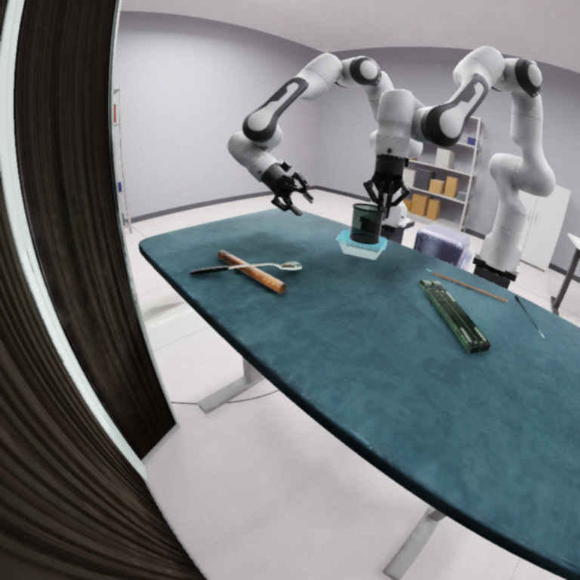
- Range to the dark translucent cup at <371, 219>?
a. 0.702 meters
b. 1.128 meters
- a
- Figure out whether the spot at <103, 302> or the clear plastic container at <356, 252> is nearer the camera.
a. the spot at <103, 302>
b. the clear plastic container at <356, 252>
- a
- Give the depth of the silver utensil at <291, 266> relative to the camera.
a. 0.658 meters
b. 1.152 meters
c. 2.017 meters
d. 3.530 meters
- a
- depth from camera for the long dark flat slab at <466, 328>
a. 0.332 meters
b. 0.500 meters
- b
- Estimate how far from the lens the spot at <328, 337> is.
a. 0.277 meters
b. 1.558 meters
c. 0.493 meters
d. 0.876 meters
- c
